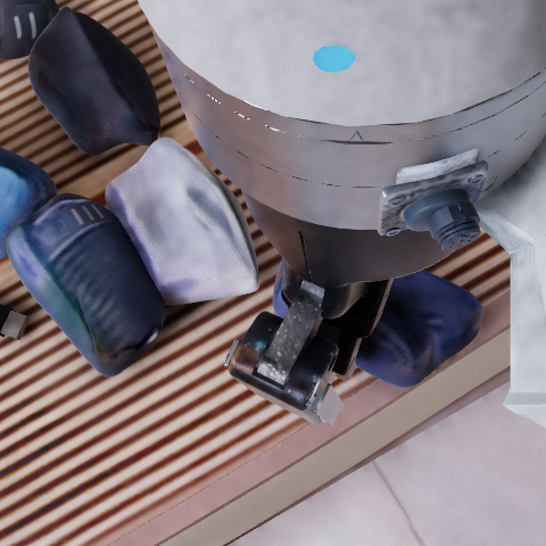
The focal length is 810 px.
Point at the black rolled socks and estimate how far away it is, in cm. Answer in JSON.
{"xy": [108, 72], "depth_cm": 39.6}
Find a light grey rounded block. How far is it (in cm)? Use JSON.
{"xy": [165, 224], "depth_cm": 37.0}
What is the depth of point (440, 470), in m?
0.795
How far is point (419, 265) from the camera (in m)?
0.217
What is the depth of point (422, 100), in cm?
12.2
